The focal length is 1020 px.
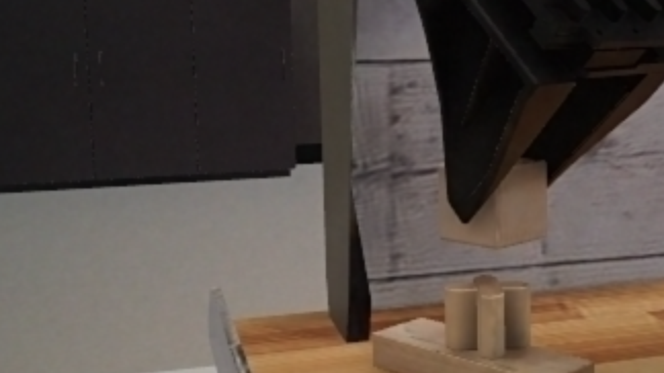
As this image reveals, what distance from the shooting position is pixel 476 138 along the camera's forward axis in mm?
360

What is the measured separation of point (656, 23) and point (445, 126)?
8.4 cm

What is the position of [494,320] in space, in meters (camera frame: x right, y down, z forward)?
(0.060, 0.049, 0.371)

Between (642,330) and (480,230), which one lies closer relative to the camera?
(480,230)

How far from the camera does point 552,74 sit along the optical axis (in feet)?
1.043

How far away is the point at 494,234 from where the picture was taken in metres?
0.366

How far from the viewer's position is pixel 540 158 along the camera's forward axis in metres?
0.384

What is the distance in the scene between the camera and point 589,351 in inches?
16.70

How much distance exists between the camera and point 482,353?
375 millimetres

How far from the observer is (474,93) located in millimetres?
347

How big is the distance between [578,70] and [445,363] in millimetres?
128

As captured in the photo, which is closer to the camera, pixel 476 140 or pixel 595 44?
pixel 595 44

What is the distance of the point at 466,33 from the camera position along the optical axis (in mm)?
355

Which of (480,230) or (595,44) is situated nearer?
(595,44)

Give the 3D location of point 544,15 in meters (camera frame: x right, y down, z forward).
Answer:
(0.065, -0.053, 0.307)

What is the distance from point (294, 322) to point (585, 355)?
141mm

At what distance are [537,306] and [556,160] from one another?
137mm
